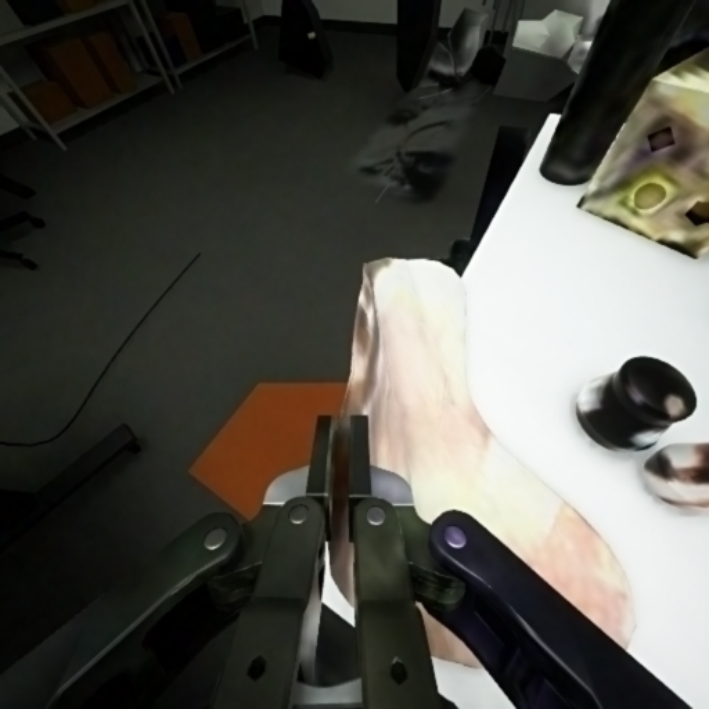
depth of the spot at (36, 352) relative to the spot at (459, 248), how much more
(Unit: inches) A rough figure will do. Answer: Close to 13 inches.
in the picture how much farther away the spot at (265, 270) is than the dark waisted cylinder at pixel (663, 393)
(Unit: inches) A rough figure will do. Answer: It's 45 inches deeper.
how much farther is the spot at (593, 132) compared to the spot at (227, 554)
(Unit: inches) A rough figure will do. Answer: The spot at (593, 132) sits 12 inches further back.
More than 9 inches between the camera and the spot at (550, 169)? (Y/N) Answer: Y.
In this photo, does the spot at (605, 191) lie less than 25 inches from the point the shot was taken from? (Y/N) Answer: Y.
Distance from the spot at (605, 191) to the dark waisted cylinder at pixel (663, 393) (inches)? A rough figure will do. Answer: Approximately 12 inches.
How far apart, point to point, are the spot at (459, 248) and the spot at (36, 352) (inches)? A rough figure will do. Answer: It comes to 64 inches.
